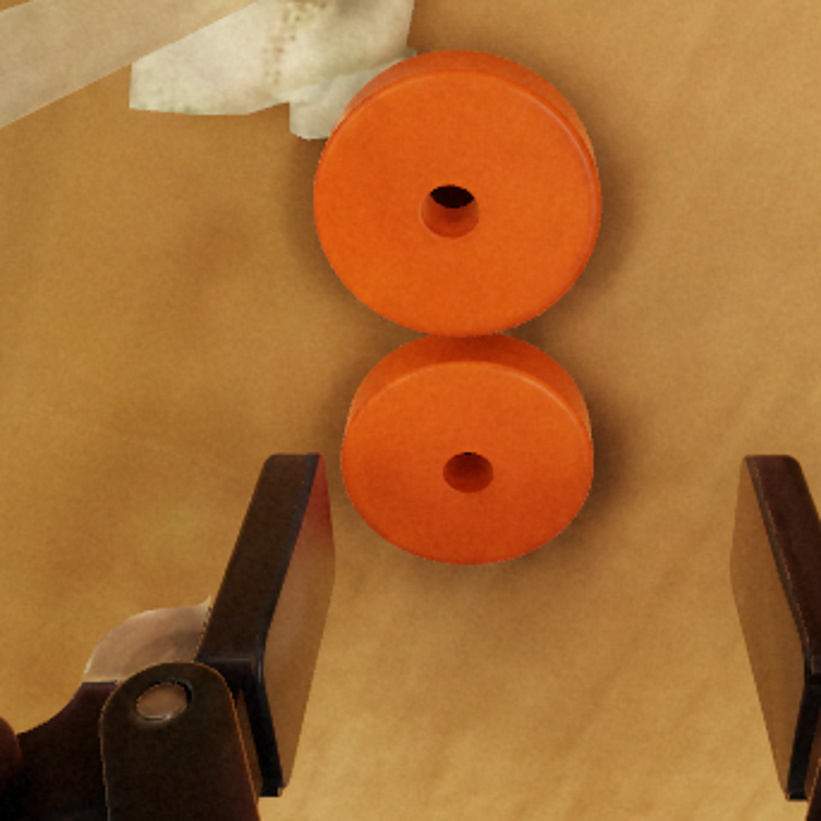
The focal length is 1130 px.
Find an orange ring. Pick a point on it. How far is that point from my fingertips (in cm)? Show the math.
Where the fingertips would meet: pixel (532, 491), depth ~ 15.4 cm
Orange ring: pixel (441, 400), depth ~ 15.8 cm
Ahead = object depth - fingertip depth = 15.8 - 15.4 = 0.4 cm
Right of the fingertips ~ -1.3 cm
Down from the fingertips ~ -1.2 cm
Straight-line distance = sqrt(ahead**2 + right**2 + down**2) = sqrt(0.4**2 + (-1.3)**2 + (-1.2)**2) = 1.8 cm
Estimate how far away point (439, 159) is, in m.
0.14
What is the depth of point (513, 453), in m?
0.16
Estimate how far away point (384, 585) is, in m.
0.19
